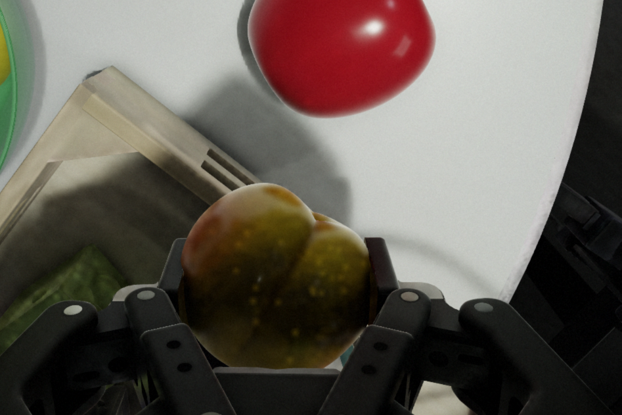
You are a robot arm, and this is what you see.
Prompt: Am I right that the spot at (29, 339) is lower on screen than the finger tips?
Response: yes

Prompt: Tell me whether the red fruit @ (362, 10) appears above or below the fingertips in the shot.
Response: above

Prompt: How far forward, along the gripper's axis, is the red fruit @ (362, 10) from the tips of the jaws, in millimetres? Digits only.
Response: 45

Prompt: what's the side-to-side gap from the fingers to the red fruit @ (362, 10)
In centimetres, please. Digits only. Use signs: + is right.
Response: +3.1

